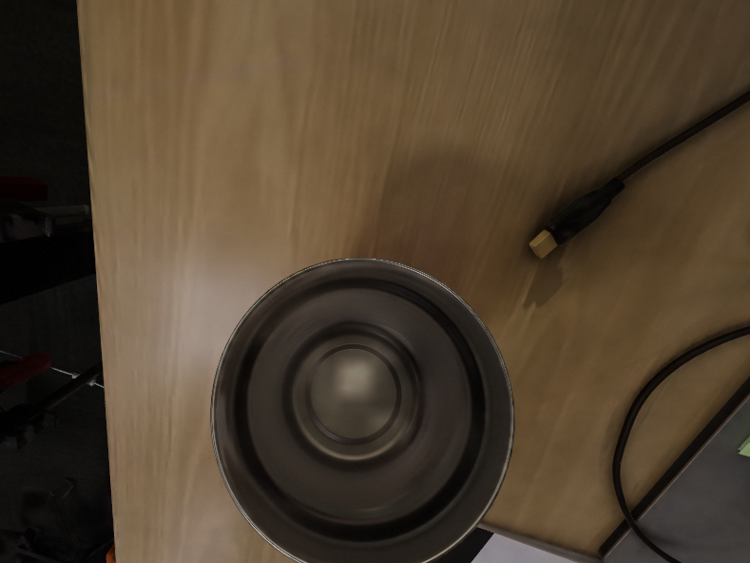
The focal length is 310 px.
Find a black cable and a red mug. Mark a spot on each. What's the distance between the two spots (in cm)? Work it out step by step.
Black cable: pixel (600, 202), depth ≈ 16.6 cm
Red mug: pixel (353, 348), depth ≈ 17.4 cm
Offset across the image ≈ 15.4 cm
Depth offset = 17.4 - 16.6 = 0.8 cm
Distance = √(offset across the image² + depth offset²) = √(15.4² + 0.8²) = 15.4 cm
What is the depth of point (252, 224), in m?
0.187
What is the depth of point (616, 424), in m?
0.230
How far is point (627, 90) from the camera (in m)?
0.161
